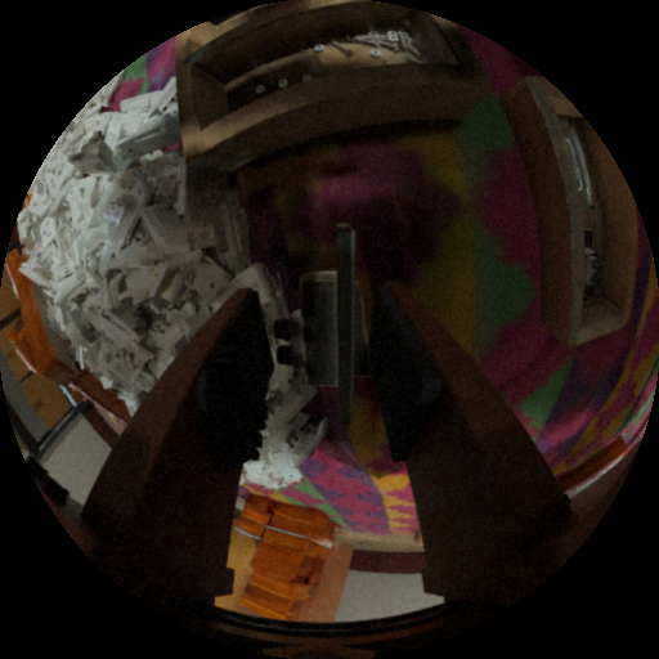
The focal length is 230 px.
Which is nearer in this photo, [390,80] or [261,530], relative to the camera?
[390,80]

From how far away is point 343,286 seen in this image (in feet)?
0.17

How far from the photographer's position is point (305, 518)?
40.0cm

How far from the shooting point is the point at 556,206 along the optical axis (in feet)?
0.22

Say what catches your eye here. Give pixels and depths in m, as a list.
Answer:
- stacked orange box (303, 543): 0.343 m
- white switch (330, 334): 0.058 m

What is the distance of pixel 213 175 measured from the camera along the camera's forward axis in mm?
103

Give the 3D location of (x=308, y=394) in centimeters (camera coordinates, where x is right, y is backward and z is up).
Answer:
(-1.6, -16.8, -4.9)

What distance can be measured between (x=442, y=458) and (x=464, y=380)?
1.2 cm

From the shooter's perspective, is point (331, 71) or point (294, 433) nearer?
point (331, 71)

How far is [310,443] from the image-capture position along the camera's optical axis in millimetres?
182

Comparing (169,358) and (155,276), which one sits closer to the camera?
(155,276)

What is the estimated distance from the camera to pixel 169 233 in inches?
3.98

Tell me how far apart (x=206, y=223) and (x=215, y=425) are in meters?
0.12

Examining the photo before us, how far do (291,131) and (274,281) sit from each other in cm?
8.7

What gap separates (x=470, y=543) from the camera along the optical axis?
0.047 feet

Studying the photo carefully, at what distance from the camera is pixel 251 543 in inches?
23.42

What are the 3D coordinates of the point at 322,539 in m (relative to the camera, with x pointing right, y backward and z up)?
(-0.018, -0.397, -0.522)

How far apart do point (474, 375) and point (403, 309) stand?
0.070 ft
